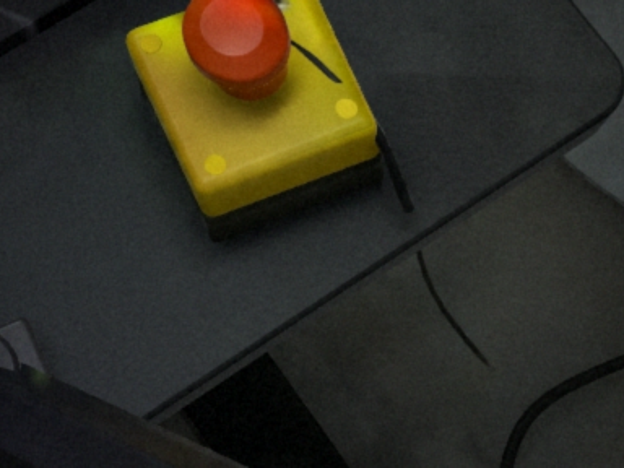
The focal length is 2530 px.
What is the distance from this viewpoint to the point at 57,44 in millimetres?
1012

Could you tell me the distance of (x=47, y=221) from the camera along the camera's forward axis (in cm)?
98.2

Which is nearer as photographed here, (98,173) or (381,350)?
(98,173)

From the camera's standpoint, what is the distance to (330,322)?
1770 mm

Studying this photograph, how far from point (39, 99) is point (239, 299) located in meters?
0.117

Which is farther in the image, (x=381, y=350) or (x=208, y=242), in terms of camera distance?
(x=381, y=350)

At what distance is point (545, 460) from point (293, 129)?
2.725 feet

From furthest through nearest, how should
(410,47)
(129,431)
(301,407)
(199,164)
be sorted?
(301,407) > (410,47) > (199,164) > (129,431)

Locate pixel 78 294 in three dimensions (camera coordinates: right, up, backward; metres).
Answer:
(-0.089, -0.023, -0.970)

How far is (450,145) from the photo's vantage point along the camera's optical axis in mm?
994

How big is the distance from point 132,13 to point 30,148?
7.1cm

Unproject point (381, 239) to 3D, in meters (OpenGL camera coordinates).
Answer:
(0.027, -0.002, -0.978)

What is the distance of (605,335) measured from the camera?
1.764 metres

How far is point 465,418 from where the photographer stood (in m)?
1.741

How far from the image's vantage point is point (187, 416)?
1666 millimetres

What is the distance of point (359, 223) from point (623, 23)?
88.6cm

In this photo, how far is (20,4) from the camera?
1.006 meters
